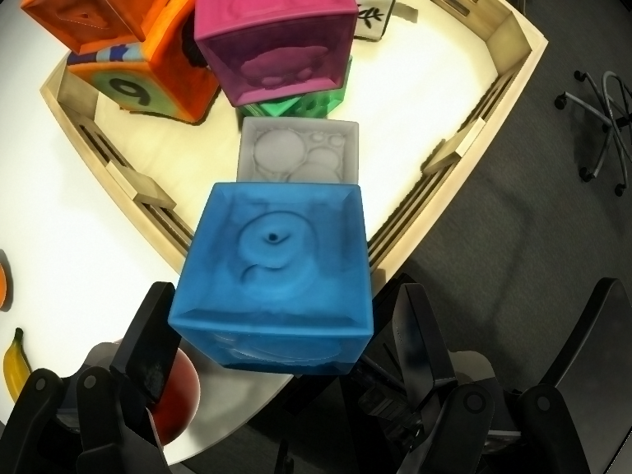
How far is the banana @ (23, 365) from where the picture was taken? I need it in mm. 159 millimetres
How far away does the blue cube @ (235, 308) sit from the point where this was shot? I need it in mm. 72 millimetres
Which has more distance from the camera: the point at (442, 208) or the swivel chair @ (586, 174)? the swivel chair @ (586, 174)
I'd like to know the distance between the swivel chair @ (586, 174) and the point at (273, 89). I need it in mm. 1559 millimetres
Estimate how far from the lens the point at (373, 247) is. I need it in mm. 166 millimetres
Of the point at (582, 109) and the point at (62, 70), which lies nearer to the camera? the point at (62, 70)
